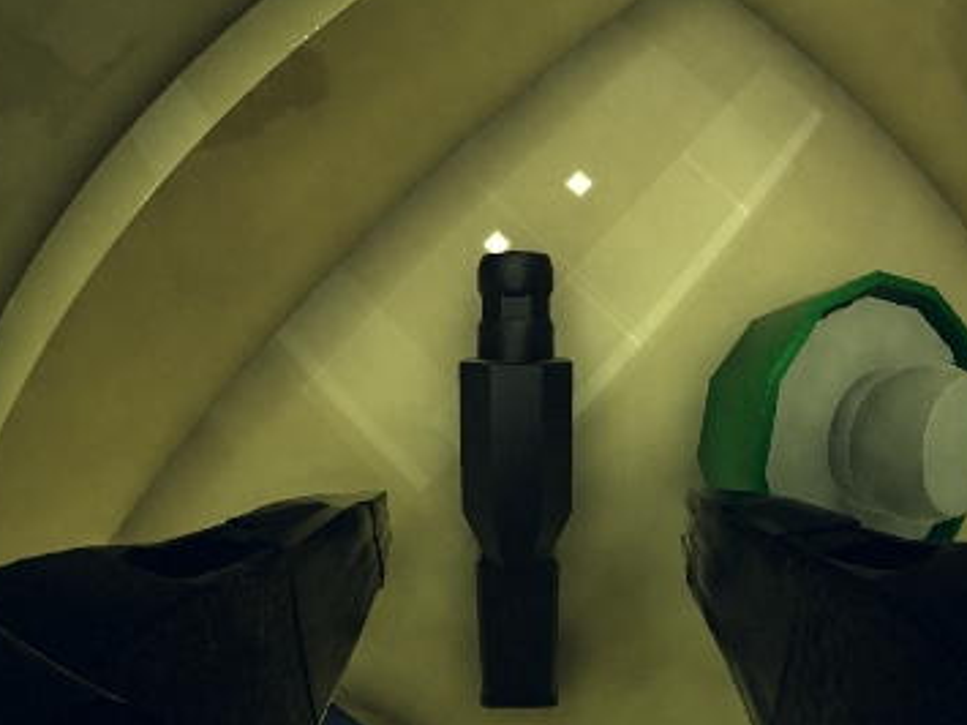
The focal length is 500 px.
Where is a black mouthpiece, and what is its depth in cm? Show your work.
Position in the image: (510, 620)
Edges: (460, 479), (572, 479)
Size in the image = 572 − 460 = 112 px
Actual size ≈ 2.0 cm
Depth = focal length × actual size / size in the image = 500 × 2.0 / 112 = 8.9 cm
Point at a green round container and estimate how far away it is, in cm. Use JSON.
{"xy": [777, 344], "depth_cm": 8.2}
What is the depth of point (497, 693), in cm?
8.4
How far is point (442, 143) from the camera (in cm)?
10.6
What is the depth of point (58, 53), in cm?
3.5
